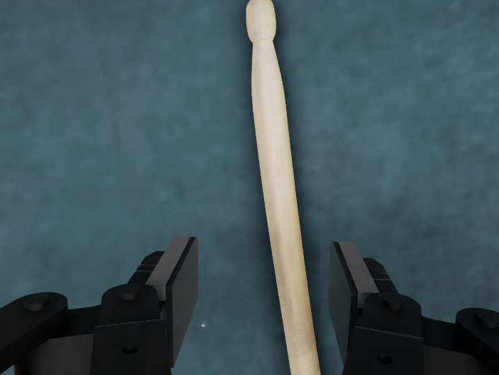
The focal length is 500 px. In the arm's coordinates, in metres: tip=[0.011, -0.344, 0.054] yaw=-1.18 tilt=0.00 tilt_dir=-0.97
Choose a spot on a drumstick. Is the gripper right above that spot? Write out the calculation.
Drumstick: at (276, 147)
Going straight down, the gripper lands at: (266, 199)
Offset right in the image ≈ 0.003 m
Offset up in the image ≈ 0.026 m
Image right, in the arm's axes = (cos(yaw), sin(yaw)) = (cos(-1.18), sin(-1.18)) = (0.381, -0.925)
Image up, in the arm's axes = (-sin(yaw), cos(yaw)) = (0.925, 0.381)
Move = offset right * image right + offset up * image up = 0.003 * (0.381, -0.925) + 0.026 * (0.925, 0.381) = (0.025, 0.007) m
Goal = tip + move = (0.011, -0.344) + (0.025, 0.007) = (0.036, -0.337) m
Length of the move = sqrt(0.025^2 + 0.007^2) = 0.026 m
Lined up (within 0.02 m)? 0.026 >= 0.02, so no
